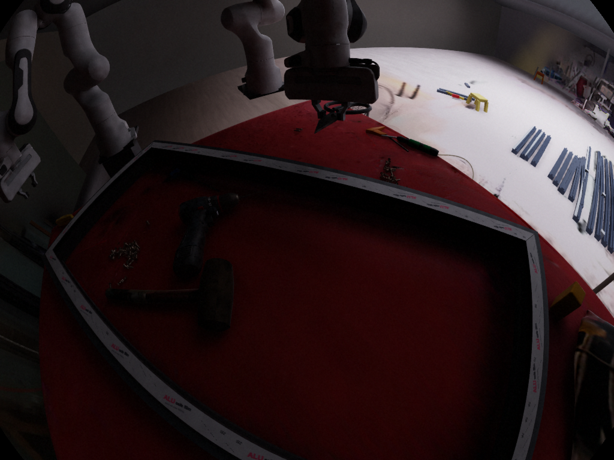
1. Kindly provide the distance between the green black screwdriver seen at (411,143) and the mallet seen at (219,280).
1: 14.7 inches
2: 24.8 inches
2
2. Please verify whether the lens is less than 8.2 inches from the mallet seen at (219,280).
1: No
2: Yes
1
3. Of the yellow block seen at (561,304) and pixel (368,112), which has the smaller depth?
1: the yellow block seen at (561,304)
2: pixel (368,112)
1
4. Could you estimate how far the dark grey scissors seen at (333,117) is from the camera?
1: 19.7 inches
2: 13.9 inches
1
